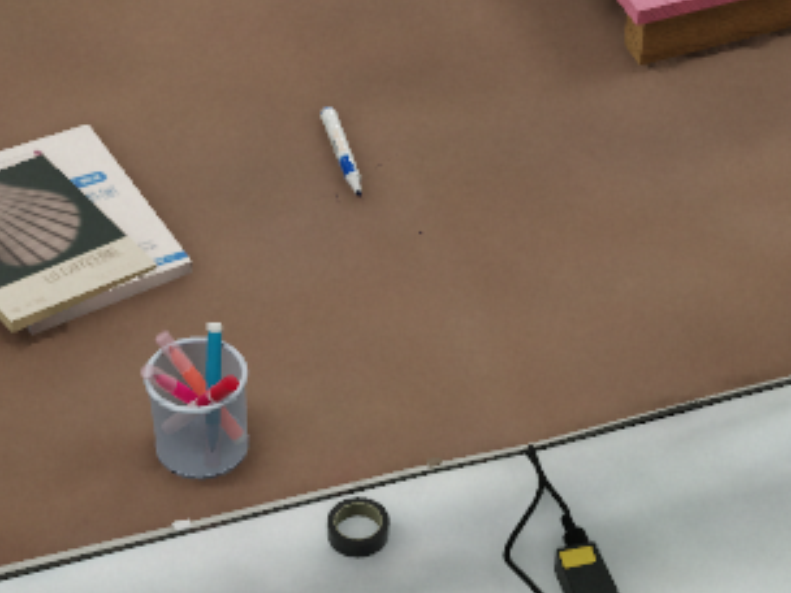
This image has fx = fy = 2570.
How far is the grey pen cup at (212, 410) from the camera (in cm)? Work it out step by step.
True size ≈ 8.4 cm
Edge pixels: (153, 421), (247, 404)
Size in pixels = sqrt((247 - 153)^2 + (421 - 404)^2) = 96 px
Distance = focal length * true size / size in pixels = 2570 * 8.4 / 96 = 224.9 cm
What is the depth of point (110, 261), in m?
2.484
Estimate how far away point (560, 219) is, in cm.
262.3
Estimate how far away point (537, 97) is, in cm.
276.9
